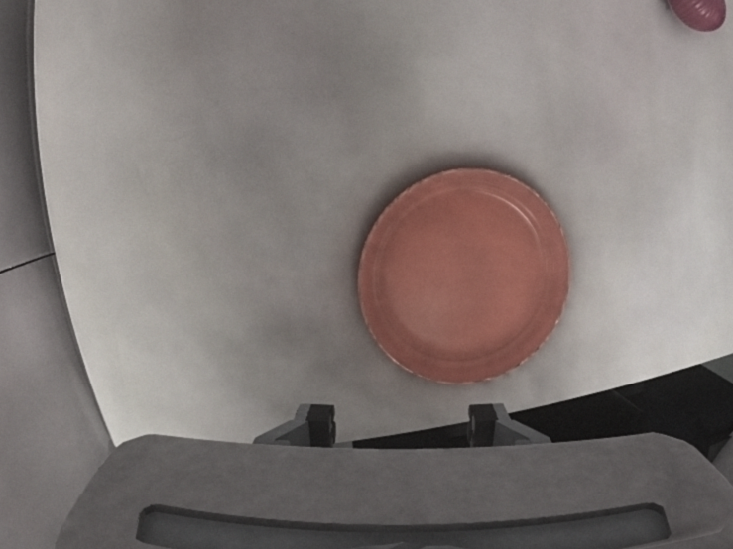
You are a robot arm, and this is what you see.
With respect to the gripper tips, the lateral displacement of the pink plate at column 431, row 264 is 0.029 m to the right.
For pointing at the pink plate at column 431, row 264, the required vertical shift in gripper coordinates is up.
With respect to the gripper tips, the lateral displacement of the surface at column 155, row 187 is 0.222 m to the left.
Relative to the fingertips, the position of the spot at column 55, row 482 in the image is lower.
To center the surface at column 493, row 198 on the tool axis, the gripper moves 0.086 m to the right and 0.082 m up.
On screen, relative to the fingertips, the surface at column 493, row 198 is higher.
